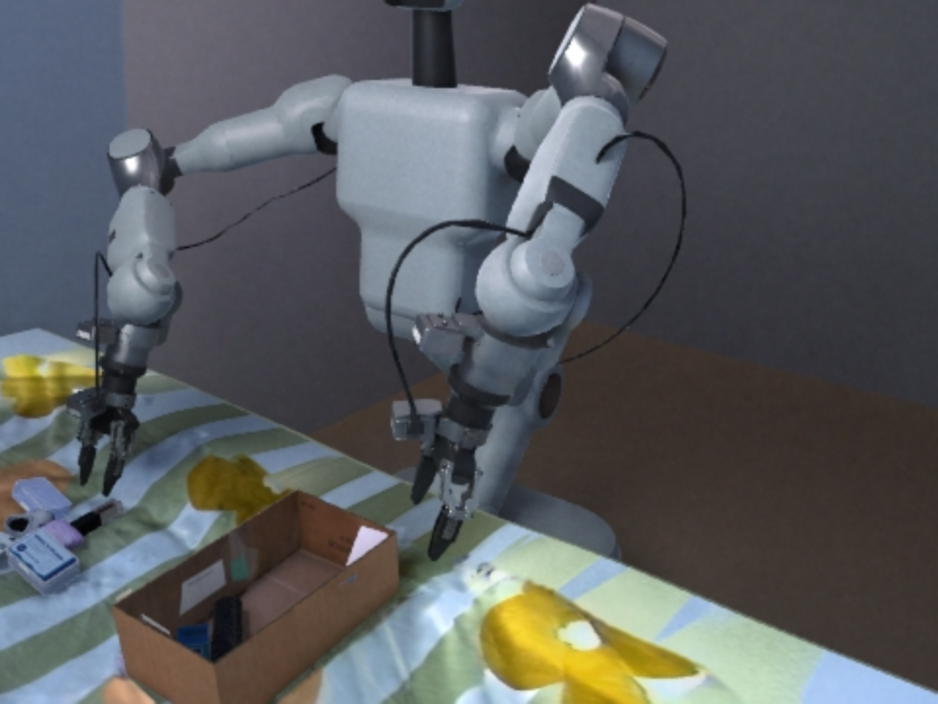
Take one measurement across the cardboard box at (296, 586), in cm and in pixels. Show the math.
Real size ≈ 36.1 cm
Edge pixels: (138, 681), (392, 529)
Apparent size = sqrt((392 - 138)^2 + (681 - 529)^2) = 296 px
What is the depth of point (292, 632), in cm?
113.6
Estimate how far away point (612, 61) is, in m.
1.089
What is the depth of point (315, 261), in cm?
285.8
